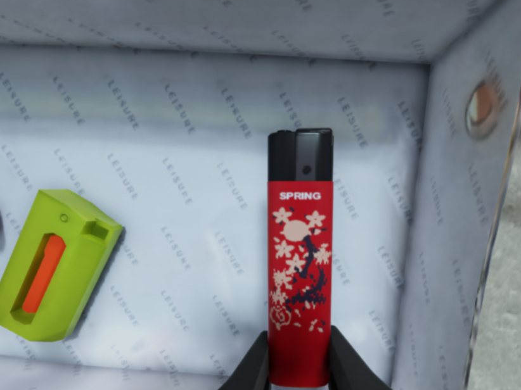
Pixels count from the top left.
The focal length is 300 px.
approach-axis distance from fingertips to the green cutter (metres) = 0.031
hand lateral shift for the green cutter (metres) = left 0.120
